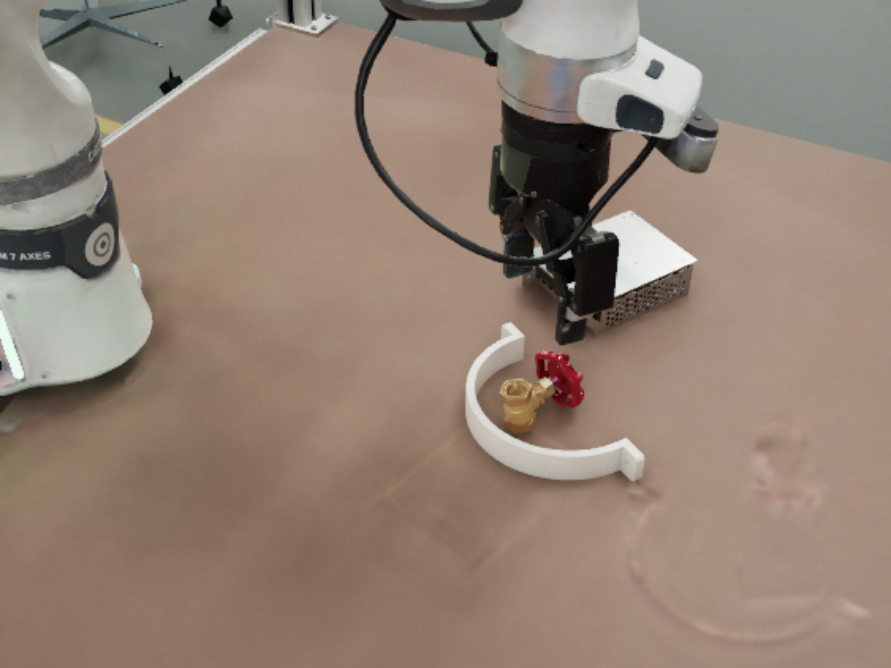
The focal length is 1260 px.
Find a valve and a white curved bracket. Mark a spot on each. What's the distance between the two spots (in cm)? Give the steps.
Valve: pixel (513, 391), depth ≈ 103.6 cm
White curved bracket: pixel (513, 455), depth ≈ 100.4 cm
Difference across the image ≈ 5.0 cm
Depth difference = 103.6 − 100.4 = 3.2 cm
Straight-line distance = √(difference across the image² + depth difference²) = √(5.0² + 3.2²) = 5.9 cm
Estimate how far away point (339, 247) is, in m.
1.229
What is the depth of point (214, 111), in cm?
141.0
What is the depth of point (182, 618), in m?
0.891
